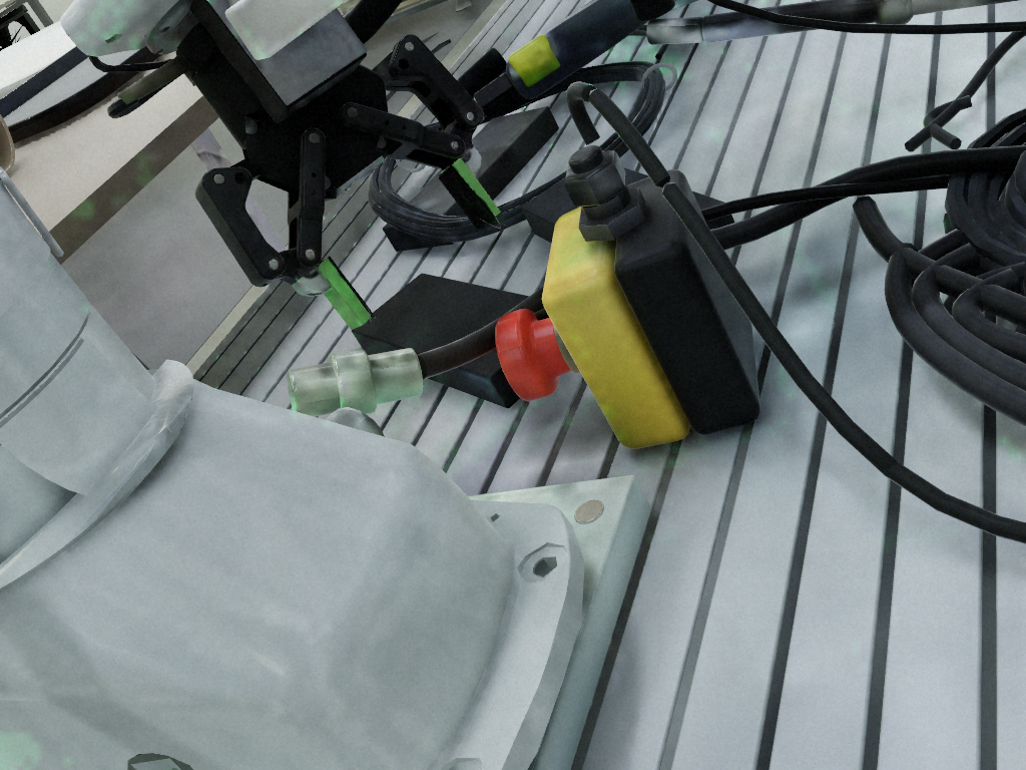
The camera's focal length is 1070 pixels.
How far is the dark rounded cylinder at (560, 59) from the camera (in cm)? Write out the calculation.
True size: about 3.7 cm
Edges: (542, 33), (571, 75)
Size in pixels = sqrt((571 - 542)^2 + (75 - 33)^2) = 51 px
Depth = focal length * true size / size in pixels = 1070 * 3.7 / 51 = 77.6 cm
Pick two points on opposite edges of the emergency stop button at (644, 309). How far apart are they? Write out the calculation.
True size: about 9.4 cm
Edges: (547, 266), (755, 358)
Size in pixels = sqrt((755 - 547)^2 + (358 - 266)^2) = 227 px
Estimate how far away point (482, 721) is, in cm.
30.6
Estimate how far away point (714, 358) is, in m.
0.407
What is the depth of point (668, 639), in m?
0.359
